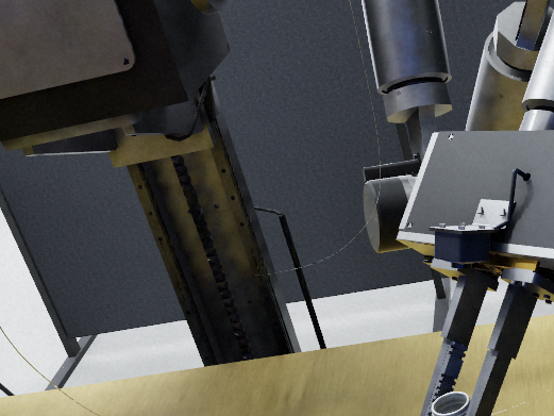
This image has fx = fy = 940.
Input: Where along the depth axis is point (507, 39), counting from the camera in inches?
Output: ~25.4 inches
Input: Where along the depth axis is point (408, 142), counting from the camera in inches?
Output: ~96.3 inches
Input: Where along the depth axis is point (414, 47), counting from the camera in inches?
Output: ~31.3 inches
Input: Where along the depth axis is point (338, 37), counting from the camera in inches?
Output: ~93.3 inches
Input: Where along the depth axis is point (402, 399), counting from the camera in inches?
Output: ~39.0 inches
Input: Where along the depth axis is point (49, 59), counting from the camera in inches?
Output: ~37.5 inches
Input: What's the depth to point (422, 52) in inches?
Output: ~31.3 inches
